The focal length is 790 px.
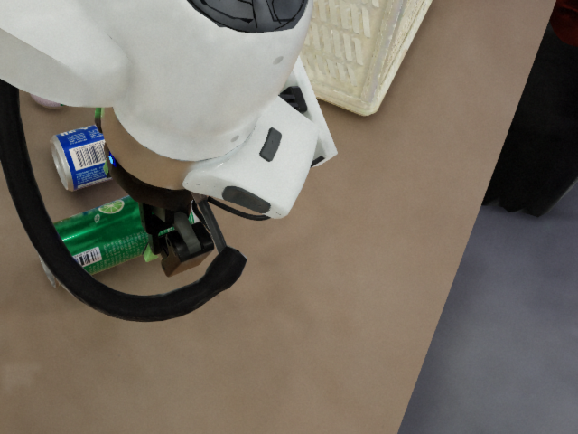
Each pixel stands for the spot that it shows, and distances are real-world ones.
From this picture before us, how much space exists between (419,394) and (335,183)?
0.976 metres

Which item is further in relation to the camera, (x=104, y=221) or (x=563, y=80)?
(x=563, y=80)

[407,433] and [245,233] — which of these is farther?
[407,433]

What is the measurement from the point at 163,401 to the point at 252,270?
14.4 centimetres

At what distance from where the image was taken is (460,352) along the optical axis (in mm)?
1711

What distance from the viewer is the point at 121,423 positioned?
0.605 m

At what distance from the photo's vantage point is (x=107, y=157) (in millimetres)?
519

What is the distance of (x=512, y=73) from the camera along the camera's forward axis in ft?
2.989

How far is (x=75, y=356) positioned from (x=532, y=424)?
124.6 cm

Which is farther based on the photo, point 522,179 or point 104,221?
point 522,179

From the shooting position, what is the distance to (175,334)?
2.152 feet

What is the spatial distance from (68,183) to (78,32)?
0.371 metres

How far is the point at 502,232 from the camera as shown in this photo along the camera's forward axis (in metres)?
1.926

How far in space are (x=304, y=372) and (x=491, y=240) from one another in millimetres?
1344

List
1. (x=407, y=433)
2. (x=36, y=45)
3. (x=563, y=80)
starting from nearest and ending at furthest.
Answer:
1. (x=36, y=45)
2. (x=407, y=433)
3. (x=563, y=80)

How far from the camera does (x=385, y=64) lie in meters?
0.778

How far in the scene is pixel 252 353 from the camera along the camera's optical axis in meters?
0.655

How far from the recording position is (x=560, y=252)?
6.276 feet

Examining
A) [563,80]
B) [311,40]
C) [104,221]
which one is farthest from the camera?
[563,80]

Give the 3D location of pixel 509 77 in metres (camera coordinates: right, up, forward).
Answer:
(0.254, 0.160, 0.907)

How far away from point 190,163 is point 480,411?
135.0 centimetres

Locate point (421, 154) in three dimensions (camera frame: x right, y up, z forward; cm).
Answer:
(13.7, 6.5, 81.6)

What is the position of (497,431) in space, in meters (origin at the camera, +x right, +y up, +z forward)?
(0.425, -0.438, 1.612)
